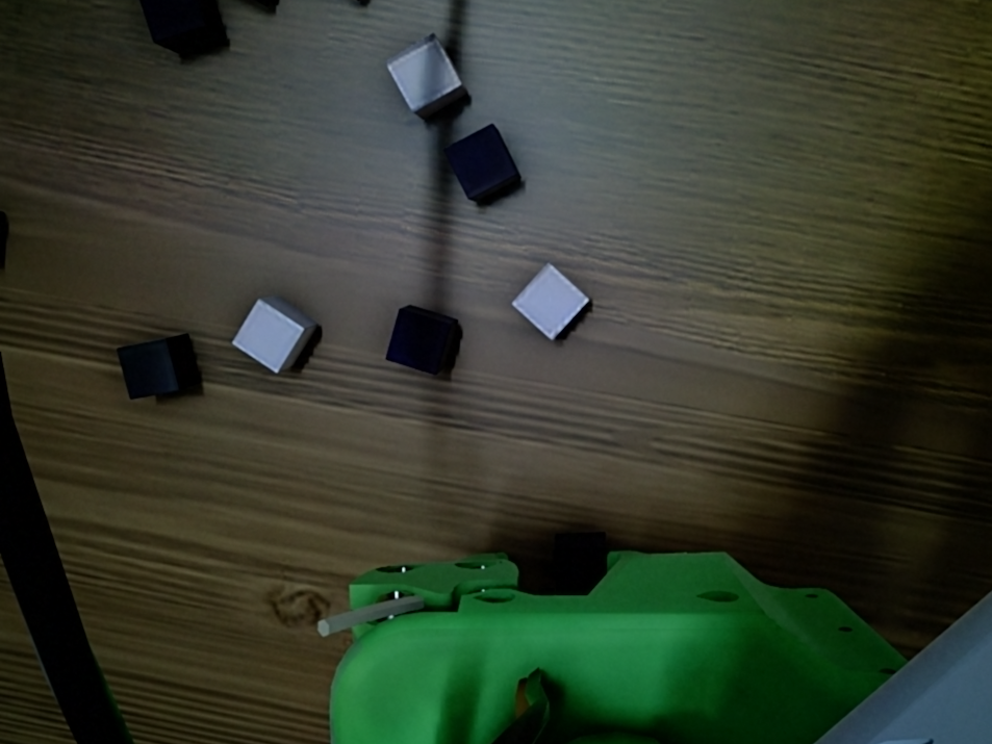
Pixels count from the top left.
The approach depth from the fingertips to point <27, 325> is about 0.9cm.
In the plane at right angles to the fingers, the tool must move to align with point <27, 325> by 11.0cm left and 5.2cm up.
To bring the tool in line with point <80, 176>, nudge it left.
